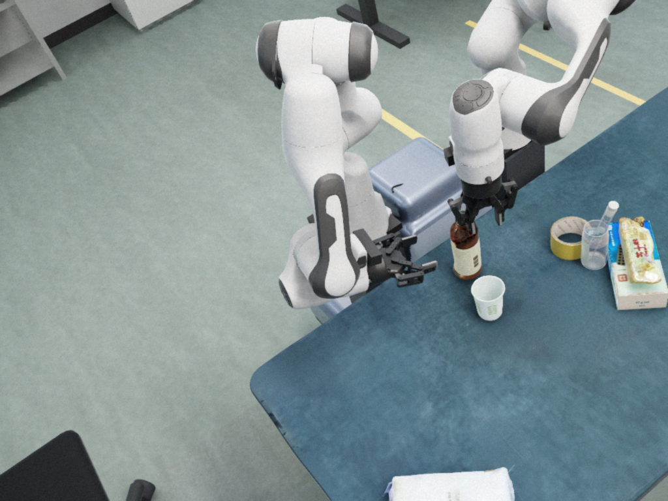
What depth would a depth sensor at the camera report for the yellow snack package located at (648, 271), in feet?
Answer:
4.7 ft
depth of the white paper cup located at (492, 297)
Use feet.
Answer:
5.2 ft
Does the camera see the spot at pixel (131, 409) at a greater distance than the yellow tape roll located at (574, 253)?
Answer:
yes
